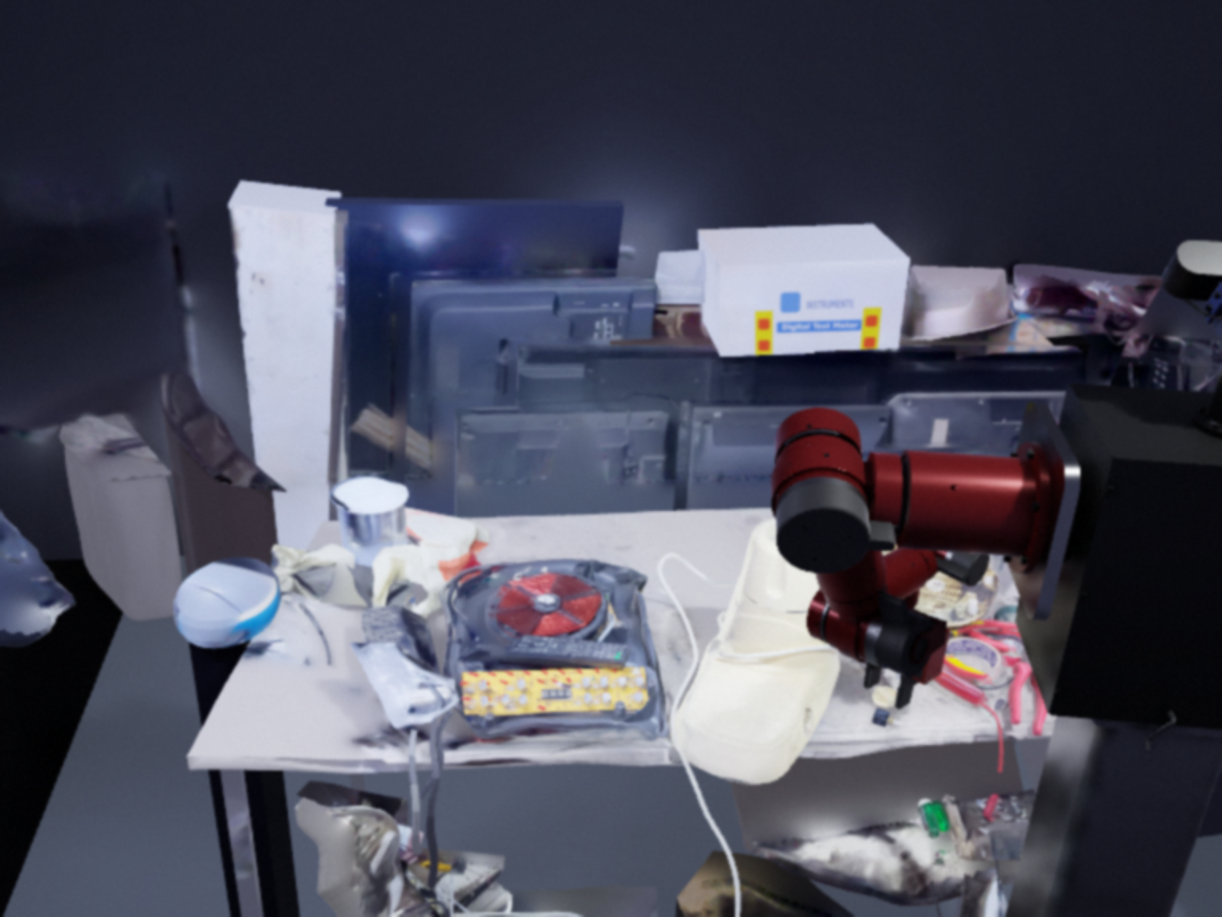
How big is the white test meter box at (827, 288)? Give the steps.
Real size ~ 53.3 cm
Edge pixels: (705, 293), (906, 286)
Size in pixels = sqrt((906 - 705)**2 + (293 - 286)**2) = 201 px
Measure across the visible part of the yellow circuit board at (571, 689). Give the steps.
Real size ~ 27.5 cm
Edge pixels: (463, 693), (645, 687)
Size in pixels = sqrt((645 - 463)**2 + (693 - 687)**2) = 182 px
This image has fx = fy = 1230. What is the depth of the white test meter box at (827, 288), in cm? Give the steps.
Distance = focal length * real size / size in pixels = 1230 * 53.3 / 201 = 326.2 cm
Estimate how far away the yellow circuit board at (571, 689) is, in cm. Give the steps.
Distance = focal length * real size / size in pixels = 1230 * 27.5 / 182 = 185.9 cm
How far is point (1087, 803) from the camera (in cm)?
142.3
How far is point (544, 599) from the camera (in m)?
2.040
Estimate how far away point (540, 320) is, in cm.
333.1
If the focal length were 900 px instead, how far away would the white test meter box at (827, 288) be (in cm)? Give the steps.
Distance = focal length * real size / size in pixels = 900 * 53.3 / 201 = 238.7 cm
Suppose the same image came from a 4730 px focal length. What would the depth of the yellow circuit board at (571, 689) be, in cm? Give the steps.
Distance = focal length * real size / size in pixels = 4730 * 27.5 / 182 = 714.7 cm
